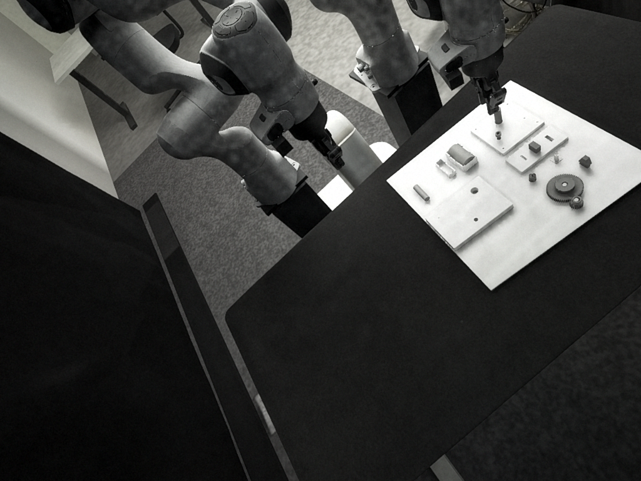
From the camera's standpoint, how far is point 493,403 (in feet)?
2.153

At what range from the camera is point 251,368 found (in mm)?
928

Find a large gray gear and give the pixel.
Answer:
(574, 190)

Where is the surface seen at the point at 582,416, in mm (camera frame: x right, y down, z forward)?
(842, 564, 1196)

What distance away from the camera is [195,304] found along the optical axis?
223.0cm

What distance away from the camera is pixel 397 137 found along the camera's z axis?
136.7 centimetres

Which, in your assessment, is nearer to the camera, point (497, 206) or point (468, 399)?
point (468, 399)

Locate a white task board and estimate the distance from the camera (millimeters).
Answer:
[478,217], 792 millimeters

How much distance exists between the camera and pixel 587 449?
1156 mm

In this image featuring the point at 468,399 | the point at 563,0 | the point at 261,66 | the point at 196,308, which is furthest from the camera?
the point at 196,308

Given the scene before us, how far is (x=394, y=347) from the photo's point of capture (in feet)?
2.561

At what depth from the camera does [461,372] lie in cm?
70.1

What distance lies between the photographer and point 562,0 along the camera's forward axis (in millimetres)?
1183

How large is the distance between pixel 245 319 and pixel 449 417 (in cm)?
55.5

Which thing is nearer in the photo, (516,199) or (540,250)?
(540,250)

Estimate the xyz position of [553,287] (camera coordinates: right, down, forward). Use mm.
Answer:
(430, 86, 689)

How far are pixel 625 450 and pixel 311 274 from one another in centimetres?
109.5

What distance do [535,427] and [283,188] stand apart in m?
1.142

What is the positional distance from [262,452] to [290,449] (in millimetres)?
991
